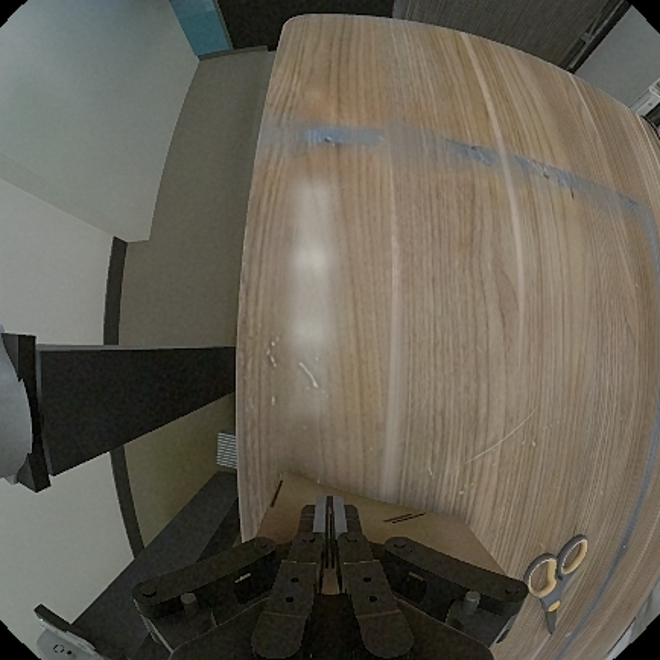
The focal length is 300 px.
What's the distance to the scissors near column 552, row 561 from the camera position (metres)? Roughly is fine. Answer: ~0.19 m
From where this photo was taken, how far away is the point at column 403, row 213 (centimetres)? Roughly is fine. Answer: ~21 cm
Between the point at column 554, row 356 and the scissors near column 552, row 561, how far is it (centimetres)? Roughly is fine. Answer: ~22 cm
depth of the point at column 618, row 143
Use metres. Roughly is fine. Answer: ~0.21 m
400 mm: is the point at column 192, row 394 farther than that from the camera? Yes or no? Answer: Yes
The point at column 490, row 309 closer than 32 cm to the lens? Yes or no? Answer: Yes
